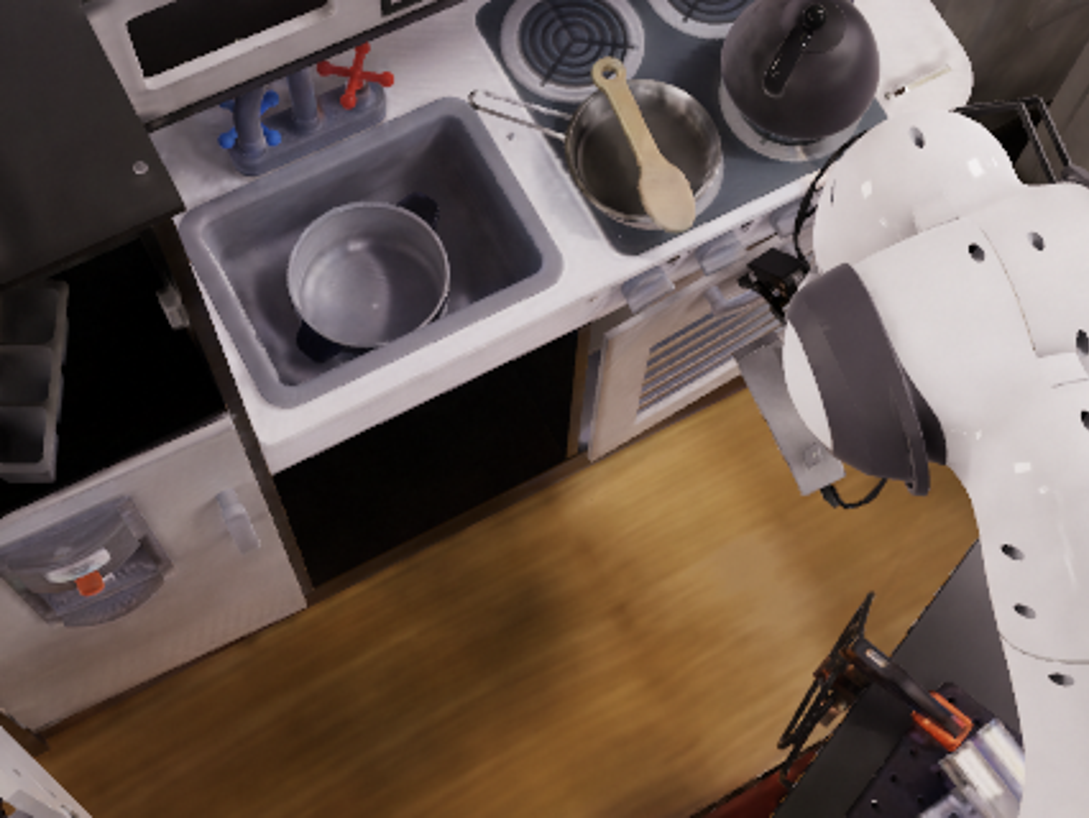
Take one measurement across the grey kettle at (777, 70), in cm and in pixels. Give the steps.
True span ≈ 12.4 cm
Edges: (720, 70), (878, 70)
Apparent span = 878 − 720 = 158 px
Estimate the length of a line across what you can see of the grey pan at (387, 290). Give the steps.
True span ≈ 12.6 cm
Edges: (289, 292), (449, 265)
Apparent span = √((449 − 289)² + (292 − 265)²) = 162 px
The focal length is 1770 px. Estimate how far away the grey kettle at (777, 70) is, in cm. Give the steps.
Depth = focal length × true span / apparent span = 1770 × 12.4 / 158 = 138.9 cm
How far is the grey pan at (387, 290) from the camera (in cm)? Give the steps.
Depth = focal length × true span / apparent span = 1770 × 12.6 / 162 = 137.7 cm
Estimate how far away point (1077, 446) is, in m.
0.790
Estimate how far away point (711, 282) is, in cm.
150.9
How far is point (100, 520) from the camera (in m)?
1.250
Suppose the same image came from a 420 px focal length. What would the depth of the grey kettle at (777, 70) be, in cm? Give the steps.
Depth = focal length × true span / apparent span = 420 × 12.4 / 158 = 33.0 cm
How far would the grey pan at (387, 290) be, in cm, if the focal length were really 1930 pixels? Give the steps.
Depth = focal length × true span / apparent span = 1930 × 12.6 / 162 = 150.1 cm
